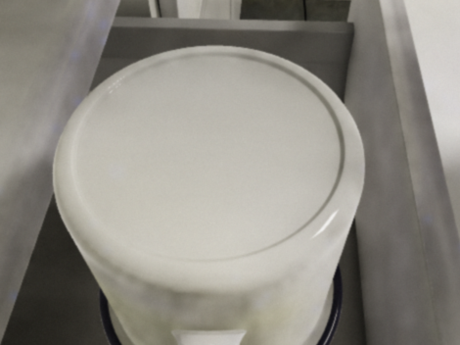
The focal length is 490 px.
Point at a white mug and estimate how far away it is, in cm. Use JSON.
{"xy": [230, 156], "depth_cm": 12.2}
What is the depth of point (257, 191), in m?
0.116
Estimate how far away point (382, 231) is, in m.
0.302
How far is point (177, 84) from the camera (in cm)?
13.7
